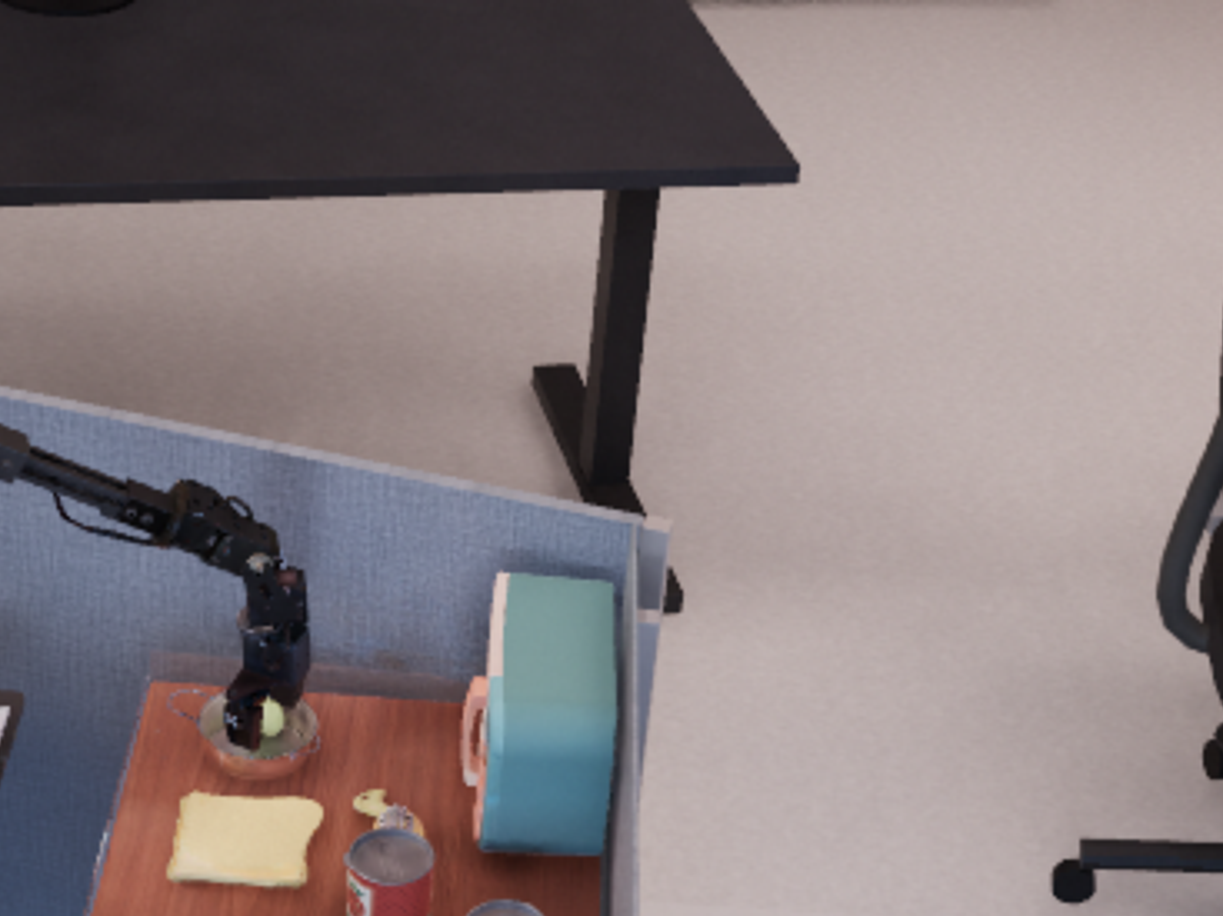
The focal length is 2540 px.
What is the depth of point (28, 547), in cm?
229.4
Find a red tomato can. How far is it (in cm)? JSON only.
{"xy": [391, 884], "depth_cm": 192.9}
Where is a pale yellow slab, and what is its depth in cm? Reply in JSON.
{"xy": [264, 827], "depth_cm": 207.1}
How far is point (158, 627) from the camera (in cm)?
231.9
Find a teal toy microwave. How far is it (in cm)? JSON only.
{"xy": [521, 784], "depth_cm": 202.4}
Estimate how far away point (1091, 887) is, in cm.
321.2
